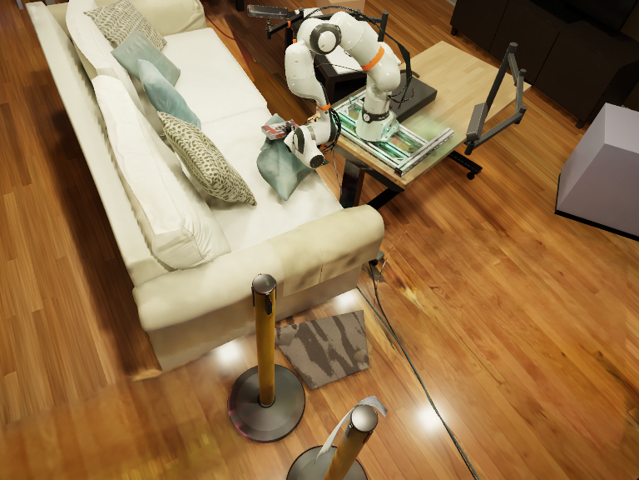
Q1. From where this photo was taken, how far away is the spot at 121,238?
1) 1.66 m 2) 1.09 m
A1. 1)

Q2. How far are the beige cloth at 299,244 and the spot at 540,232 from each other?
1) 3.38 m 2) 1.80 m 3) 6.34 m
A2. 2)

Q3. Depth of the spot at 375,383 from the viewer?
1) 4.24 m 2) 2.22 m 3) 8.11 m
A3. 2)

Q4. Checking: how far is the flat gray square at 326,347 from my camera right now?
1) 1.17 m 2) 2.28 m
A4. 2)

Q5. Which one is closer up, the belt post at 253,412 or the sofa back cushion at 173,211?
1) the sofa back cushion 2) the belt post
A5. 1)

Q6. If I'm looking through this camera, how far away is the patterned leaf pillow at 220,182?
1) 0.92 m 2) 1.32 m 3) 2.72 m 4) 1.89 m
A6. 4)

